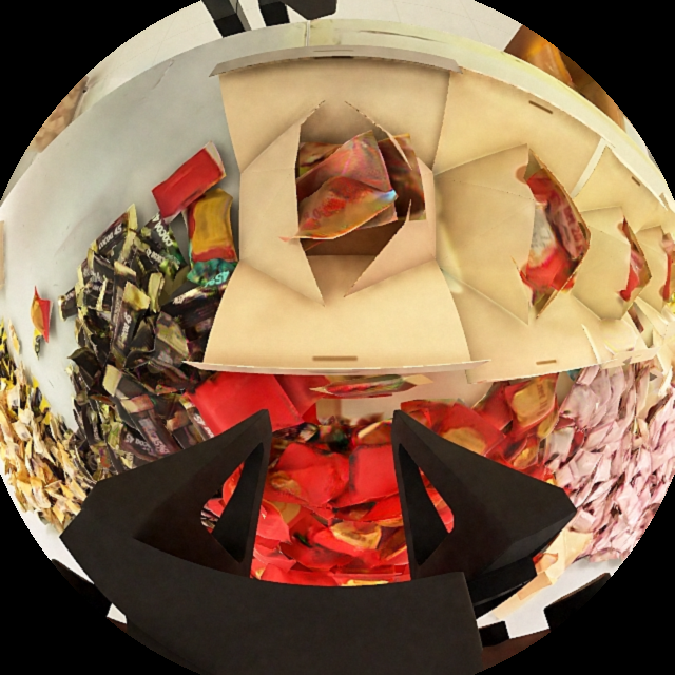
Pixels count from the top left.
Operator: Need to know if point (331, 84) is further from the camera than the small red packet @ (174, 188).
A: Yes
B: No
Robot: B: No
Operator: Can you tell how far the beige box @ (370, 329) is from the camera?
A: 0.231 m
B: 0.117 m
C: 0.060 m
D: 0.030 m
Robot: B: 0.117 m
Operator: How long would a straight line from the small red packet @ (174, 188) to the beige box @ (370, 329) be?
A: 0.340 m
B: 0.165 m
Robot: B: 0.165 m
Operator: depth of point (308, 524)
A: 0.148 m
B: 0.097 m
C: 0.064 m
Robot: A: 0.148 m
